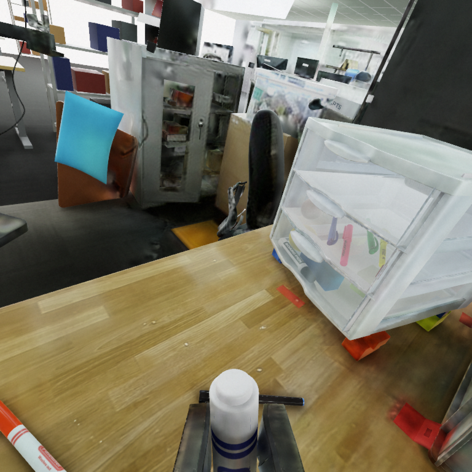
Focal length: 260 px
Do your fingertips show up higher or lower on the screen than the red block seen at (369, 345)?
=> lower
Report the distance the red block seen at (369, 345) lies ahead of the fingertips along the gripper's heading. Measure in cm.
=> around 31.9 cm
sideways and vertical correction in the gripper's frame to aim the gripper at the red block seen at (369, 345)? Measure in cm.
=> right 20.8 cm, down 10.8 cm
